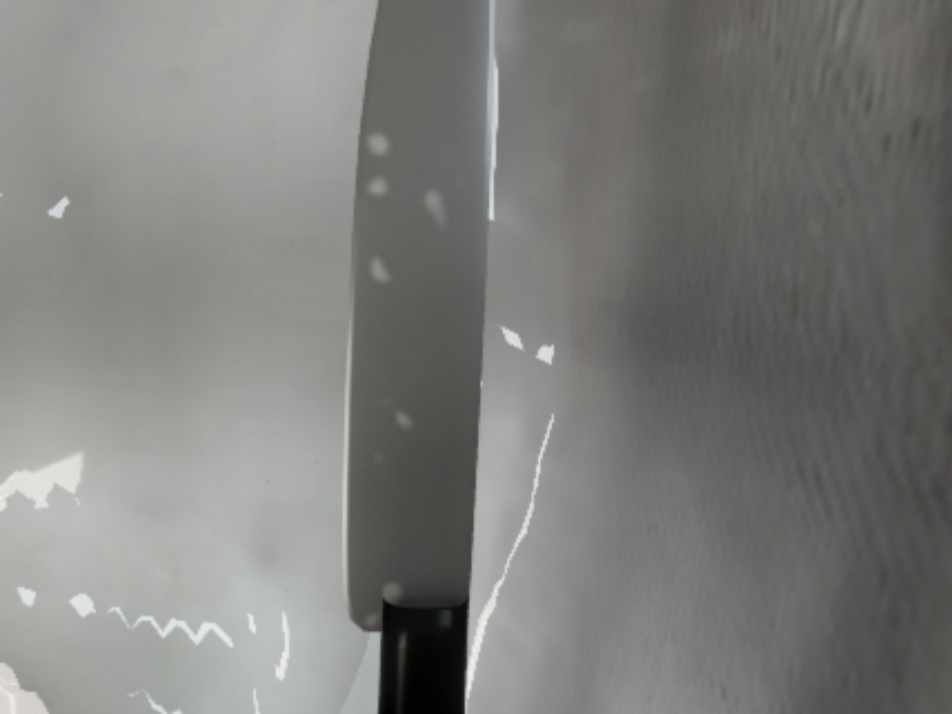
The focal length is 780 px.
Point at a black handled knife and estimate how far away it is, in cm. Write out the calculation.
Location: (421, 572)
Opposite edges: (345, 412), (480, 417)
Size in the image = sqrt((480 - 345)^2 + (417 - 412)^2) = 135 px
Real size: about 1.5 cm
Distance from the camera = focal length * real size / size in the image = 780 * 1.5 / 135 = 8.7 cm
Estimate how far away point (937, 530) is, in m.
0.091
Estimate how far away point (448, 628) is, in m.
0.090
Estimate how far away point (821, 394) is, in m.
0.112
